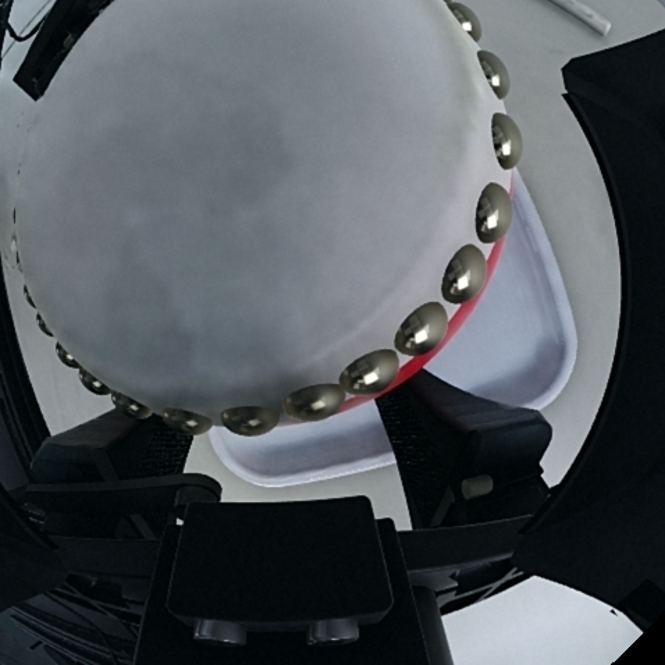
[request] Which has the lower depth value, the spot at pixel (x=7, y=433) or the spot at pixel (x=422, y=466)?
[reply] spot at pixel (x=422, y=466)
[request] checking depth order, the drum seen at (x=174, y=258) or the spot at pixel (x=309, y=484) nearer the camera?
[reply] drum seen at (x=174, y=258)
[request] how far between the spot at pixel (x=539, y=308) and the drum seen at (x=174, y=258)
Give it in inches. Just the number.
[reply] 6.2
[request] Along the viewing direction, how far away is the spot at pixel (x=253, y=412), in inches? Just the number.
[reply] 2.0
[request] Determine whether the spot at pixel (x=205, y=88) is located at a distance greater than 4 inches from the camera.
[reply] no
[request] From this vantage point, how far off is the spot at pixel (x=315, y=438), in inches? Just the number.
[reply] 6.6
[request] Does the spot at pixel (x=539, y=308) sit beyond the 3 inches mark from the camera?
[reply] yes
